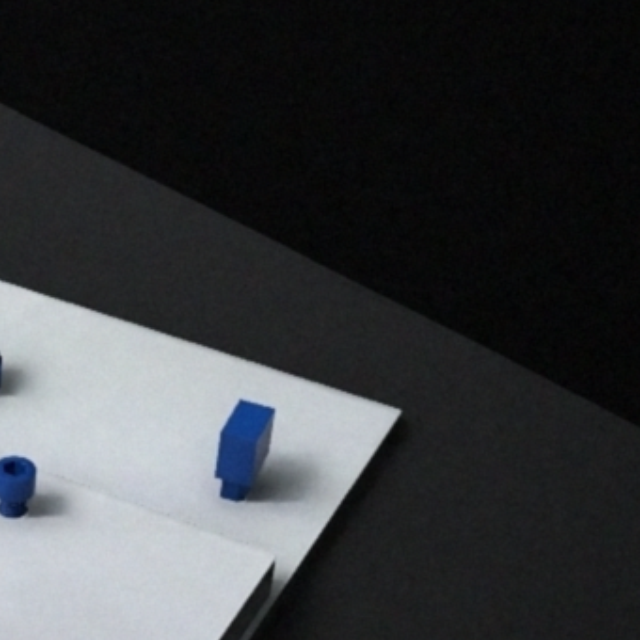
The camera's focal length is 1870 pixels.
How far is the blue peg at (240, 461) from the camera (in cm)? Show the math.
Actual size ≈ 3.1 cm
Opposite edges: (233, 500), (252, 403)
Size in the image = √((252 − 233)² + (500 − 403)²) = 99 px
Depth = focal length × actual size / size in the image = 1870 × 3.1 / 99 = 58.6 cm
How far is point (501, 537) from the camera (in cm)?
59.0
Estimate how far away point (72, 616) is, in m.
0.51
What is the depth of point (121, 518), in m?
0.55
